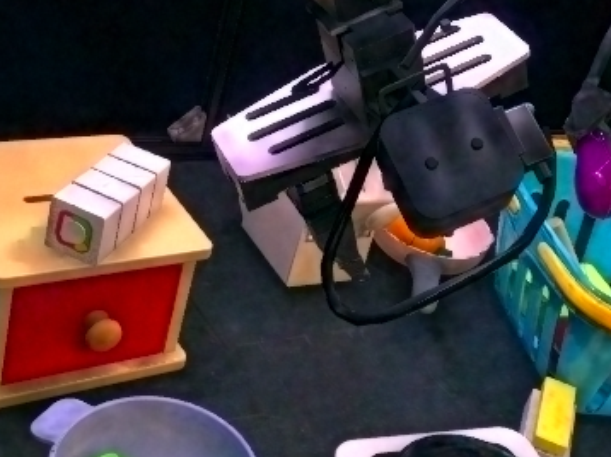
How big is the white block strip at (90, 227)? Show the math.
Actual size ≈ 4.3 cm
Opposite edges: (49, 210), (115, 238)
Size in pixels = √((115 − 49)² + (238 − 210)²) = 72 px
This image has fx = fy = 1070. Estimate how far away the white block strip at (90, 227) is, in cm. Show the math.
Depth = focal length × actual size / size in pixels = 1070 × 4.3 / 72 = 63.9 cm
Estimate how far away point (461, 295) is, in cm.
95.9
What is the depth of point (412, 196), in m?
0.41
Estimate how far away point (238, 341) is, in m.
0.82
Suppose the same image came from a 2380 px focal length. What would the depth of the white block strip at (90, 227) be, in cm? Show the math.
Depth = focal length × actual size / size in pixels = 2380 × 4.3 / 72 = 142.1 cm
